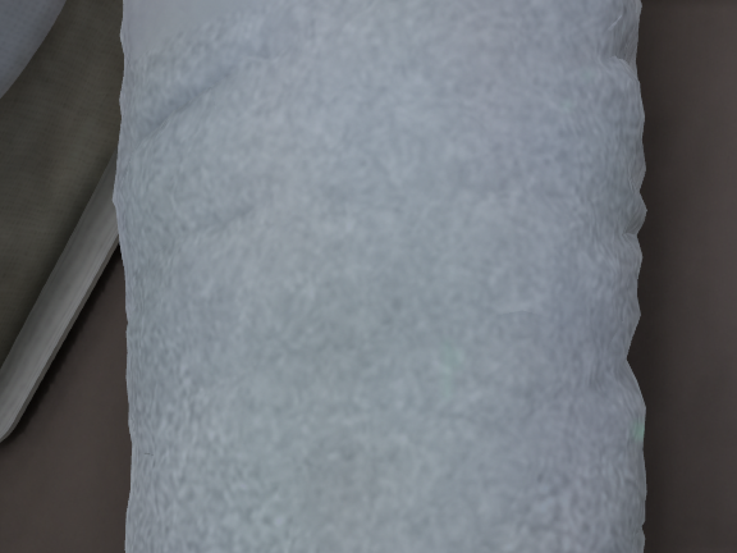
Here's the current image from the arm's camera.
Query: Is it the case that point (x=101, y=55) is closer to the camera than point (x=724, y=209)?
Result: nope
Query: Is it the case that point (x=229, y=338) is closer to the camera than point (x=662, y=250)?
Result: yep
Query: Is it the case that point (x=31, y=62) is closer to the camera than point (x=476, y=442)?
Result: nope
